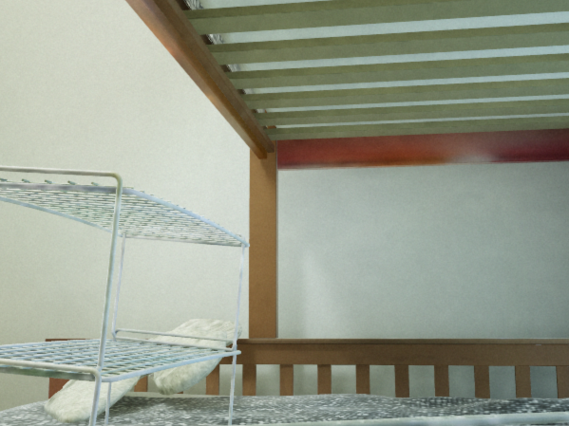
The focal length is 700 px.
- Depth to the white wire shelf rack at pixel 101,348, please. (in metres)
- 0.68 m
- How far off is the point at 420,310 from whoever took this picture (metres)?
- 1.95 m
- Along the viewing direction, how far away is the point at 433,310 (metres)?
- 1.94 m
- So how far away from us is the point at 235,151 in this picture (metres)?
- 2.09 m
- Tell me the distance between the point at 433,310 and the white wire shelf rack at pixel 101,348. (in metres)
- 1.40 m
